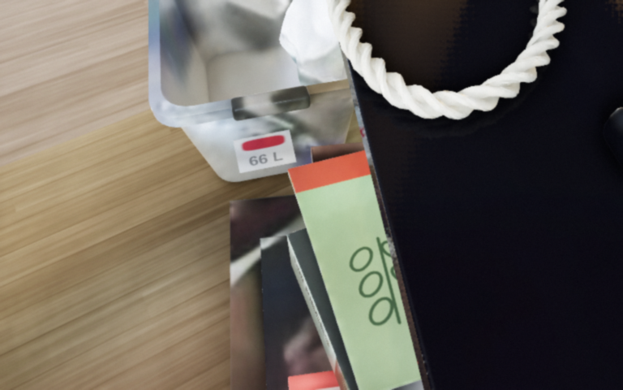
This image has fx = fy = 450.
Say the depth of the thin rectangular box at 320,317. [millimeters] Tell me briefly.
Close to 332 mm.

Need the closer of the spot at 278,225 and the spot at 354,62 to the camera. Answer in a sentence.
The spot at 354,62 is closer to the camera.

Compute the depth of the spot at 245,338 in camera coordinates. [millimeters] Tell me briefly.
Somewhere near 672 mm.

